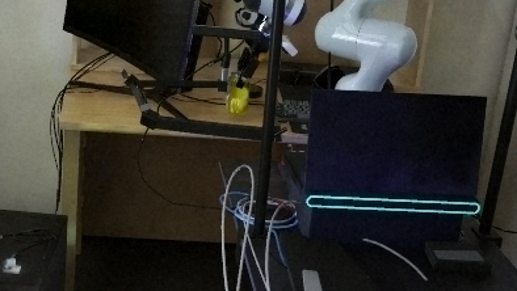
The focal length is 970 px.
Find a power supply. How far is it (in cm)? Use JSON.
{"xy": [454, 254], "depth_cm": 210.8}
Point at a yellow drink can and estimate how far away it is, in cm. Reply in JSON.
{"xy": [234, 102], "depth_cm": 286.9}
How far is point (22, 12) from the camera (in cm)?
352.0
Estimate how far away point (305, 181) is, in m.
2.106
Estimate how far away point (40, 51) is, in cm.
357.4
